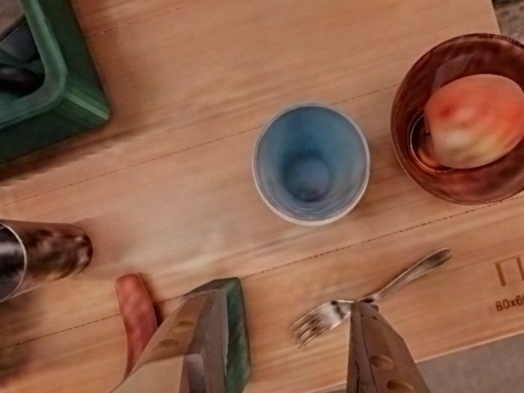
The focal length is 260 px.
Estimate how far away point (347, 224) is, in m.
0.288
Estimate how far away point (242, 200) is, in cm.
28.9
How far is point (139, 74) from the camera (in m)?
0.287
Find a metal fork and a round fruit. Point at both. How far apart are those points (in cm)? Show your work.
Metal fork: at (339, 307), depth ≈ 28.6 cm
Round fruit: at (490, 129), depth ≈ 20.5 cm
Difference across the image ≈ 19.5 cm
Depth difference = 28.6 − 20.5 = 8.1 cm
Distance = √(difference across the image² + depth difference²) = √(19.5² + 8.1²) = 21.1 cm
